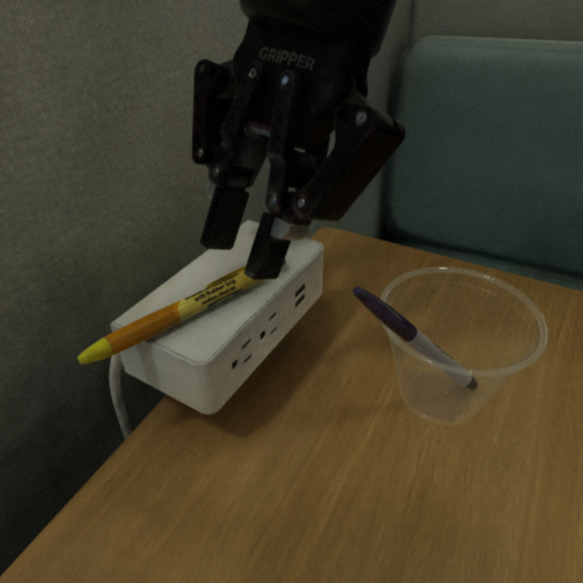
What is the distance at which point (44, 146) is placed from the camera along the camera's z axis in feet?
1.025

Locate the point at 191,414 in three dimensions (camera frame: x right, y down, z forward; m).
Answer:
(-0.069, 0.084, 0.333)

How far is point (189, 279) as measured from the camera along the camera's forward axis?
12.46 inches

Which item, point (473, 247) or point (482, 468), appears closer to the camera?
point (482, 468)

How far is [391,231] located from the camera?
1.020 m

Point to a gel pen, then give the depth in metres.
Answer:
(384,317), 0.267 metres

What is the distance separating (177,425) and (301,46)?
0.242 meters

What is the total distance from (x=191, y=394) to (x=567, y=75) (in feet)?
2.514

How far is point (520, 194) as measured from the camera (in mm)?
850

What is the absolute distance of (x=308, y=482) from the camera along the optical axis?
0.961ft

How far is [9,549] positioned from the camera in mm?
367

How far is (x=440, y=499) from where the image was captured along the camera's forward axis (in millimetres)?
284

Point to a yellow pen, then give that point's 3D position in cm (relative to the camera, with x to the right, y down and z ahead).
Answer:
(150, 322), at (-7.7, 1.7, 26.6)

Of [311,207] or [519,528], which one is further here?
[519,528]

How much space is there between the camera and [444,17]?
873 millimetres

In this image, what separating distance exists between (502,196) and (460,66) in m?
0.234

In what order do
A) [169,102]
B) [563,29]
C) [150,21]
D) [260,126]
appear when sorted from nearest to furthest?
[260,126], [150,21], [169,102], [563,29]

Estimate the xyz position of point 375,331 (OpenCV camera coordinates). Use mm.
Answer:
(69, 32, 397)

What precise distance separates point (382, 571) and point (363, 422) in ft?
0.308
